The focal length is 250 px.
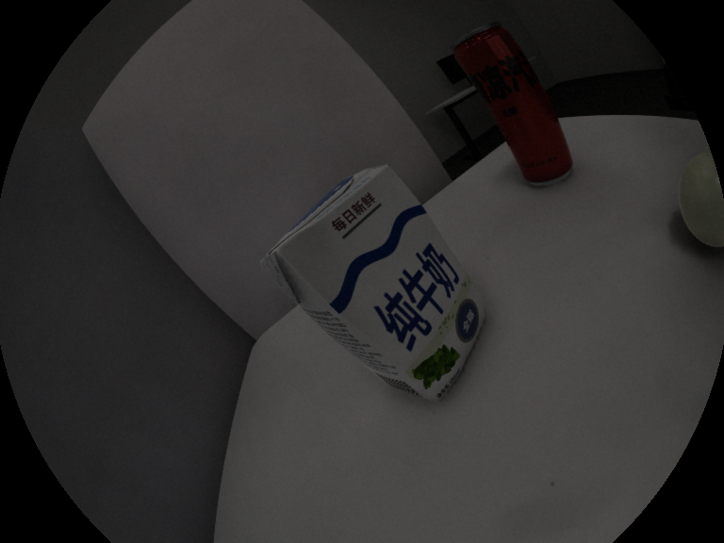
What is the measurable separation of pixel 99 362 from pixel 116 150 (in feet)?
1.041

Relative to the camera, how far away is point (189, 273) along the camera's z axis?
320 mm

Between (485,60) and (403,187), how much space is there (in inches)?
5.74

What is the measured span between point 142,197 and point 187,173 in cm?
8.8

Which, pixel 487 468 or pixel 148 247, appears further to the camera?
pixel 148 247

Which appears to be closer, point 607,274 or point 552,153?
point 607,274

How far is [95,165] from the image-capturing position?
212 millimetres

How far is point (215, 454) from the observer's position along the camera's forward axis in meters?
0.175

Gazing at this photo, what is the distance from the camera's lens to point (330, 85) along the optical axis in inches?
10.44

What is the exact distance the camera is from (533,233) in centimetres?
15.6

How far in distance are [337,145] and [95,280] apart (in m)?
0.331

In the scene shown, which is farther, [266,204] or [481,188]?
[266,204]

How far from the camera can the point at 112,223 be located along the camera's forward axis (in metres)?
0.219

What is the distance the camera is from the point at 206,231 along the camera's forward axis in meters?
0.305

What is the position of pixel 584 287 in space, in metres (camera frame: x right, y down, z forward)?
(0.120, 0.008, 0.100)

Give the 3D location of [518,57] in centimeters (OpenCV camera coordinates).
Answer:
(11.9, -16.3, 11.9)

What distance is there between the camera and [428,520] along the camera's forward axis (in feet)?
0.222
